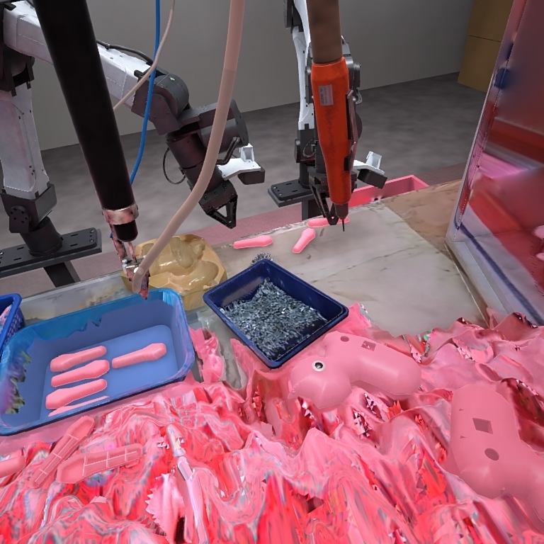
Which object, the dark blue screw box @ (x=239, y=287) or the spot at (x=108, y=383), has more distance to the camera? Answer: the dark blue screw box @ (x=239, y=287)
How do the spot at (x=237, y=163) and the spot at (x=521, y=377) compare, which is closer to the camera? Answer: the spot at (x=521, y=377)
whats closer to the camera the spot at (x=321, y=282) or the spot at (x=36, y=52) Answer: the spot at (x=36, y=52)
